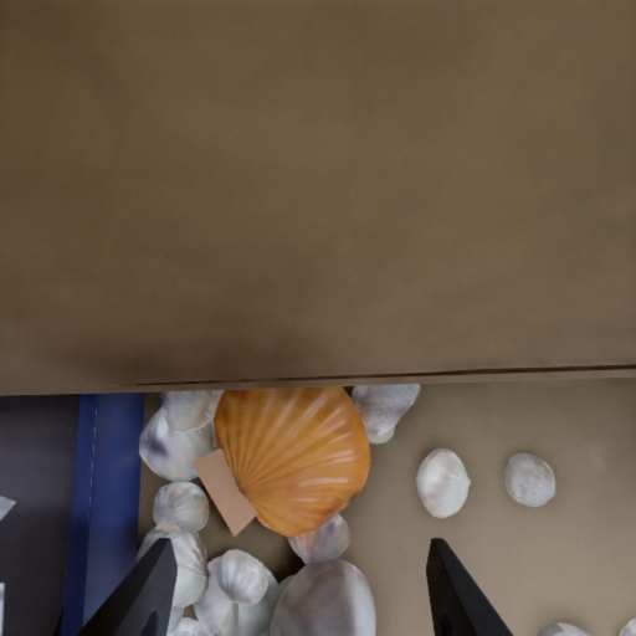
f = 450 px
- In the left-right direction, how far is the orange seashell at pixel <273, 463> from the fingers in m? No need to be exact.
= 0.01 to the left
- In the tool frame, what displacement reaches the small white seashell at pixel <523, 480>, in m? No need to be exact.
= 0.08 to the right, 0.03 down, 0.05 forward
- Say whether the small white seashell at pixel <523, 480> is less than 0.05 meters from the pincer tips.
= nope
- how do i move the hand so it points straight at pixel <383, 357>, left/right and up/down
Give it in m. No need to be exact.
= 0.02 to the right, 0.05 up
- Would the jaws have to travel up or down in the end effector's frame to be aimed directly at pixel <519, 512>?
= down
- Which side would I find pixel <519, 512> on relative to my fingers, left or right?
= right
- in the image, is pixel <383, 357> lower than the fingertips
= nope
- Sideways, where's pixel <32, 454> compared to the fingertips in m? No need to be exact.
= 0.11 to the left
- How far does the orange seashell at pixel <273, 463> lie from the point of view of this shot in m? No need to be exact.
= 0.16
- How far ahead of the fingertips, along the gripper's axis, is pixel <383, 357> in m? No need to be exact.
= 0.02
